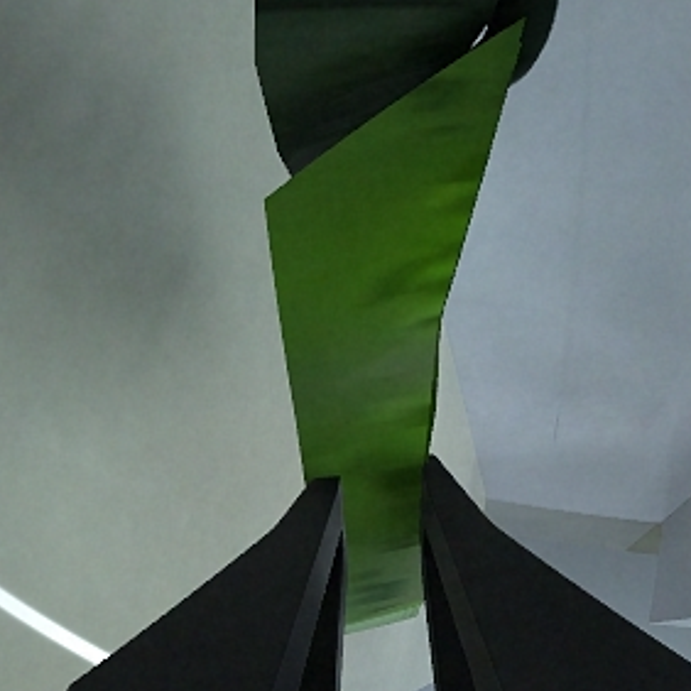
Tell me the distance from the viewpoint to the spot at (493, 535). In cm, please. Just the number.

7.5

the depth at the spot at (336, 204)? In cm, please. Just the number.

6.9

Could you check if the spot at (329, 422) is closer to the camera than 20 cm?

Yes

How far is the spot at (324, 398) to the spot at (405, 317)? In cm, please. Just the number.

1.8

So how far away from us is the spot at (405, 317) in this picture? In cm, please. Just the number.

8.5

please estimate depth for the spot at (329, 361)
In cm, please. Just the number.

8.6

How far back from the lens is the spot at (324, 398)? In cm, please. Just the number.

9.1

